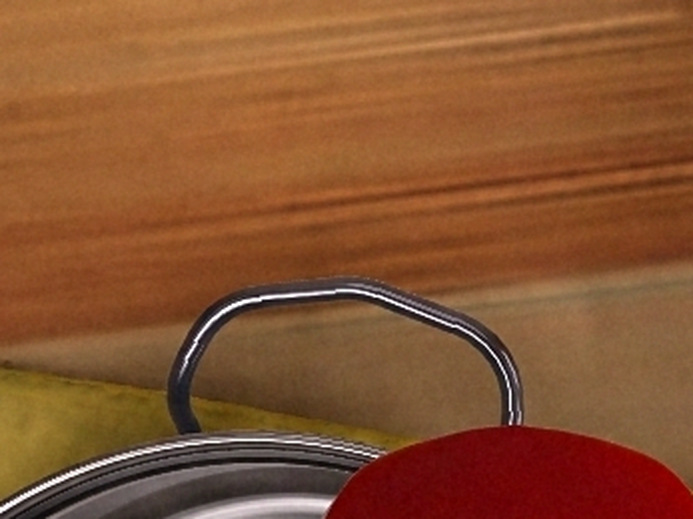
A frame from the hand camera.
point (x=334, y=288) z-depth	164 mm
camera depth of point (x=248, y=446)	163 mm
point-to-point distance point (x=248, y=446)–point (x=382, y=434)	35 mm
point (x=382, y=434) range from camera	195 mm
